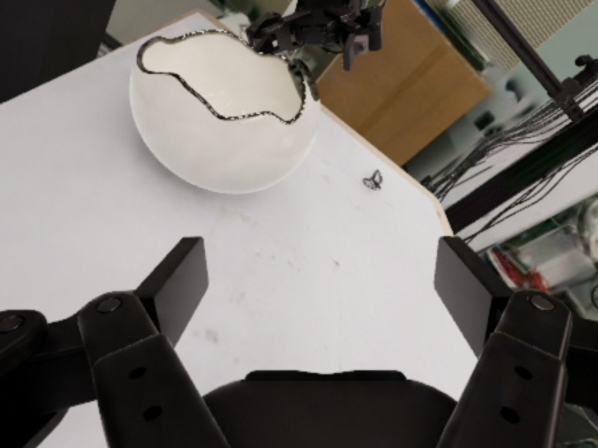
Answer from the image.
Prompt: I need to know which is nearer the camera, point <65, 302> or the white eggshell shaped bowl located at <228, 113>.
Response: point <65, 302>

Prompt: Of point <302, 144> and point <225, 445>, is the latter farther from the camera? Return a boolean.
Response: false

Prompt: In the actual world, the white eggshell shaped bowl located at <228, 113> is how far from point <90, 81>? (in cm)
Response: 10.8

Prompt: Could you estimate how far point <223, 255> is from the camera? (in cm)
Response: 23.4

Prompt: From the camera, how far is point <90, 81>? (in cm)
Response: 24.8

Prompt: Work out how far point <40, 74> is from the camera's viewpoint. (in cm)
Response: 49.7

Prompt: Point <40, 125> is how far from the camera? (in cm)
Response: 20.3

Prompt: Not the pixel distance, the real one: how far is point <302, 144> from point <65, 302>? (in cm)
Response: 15.7

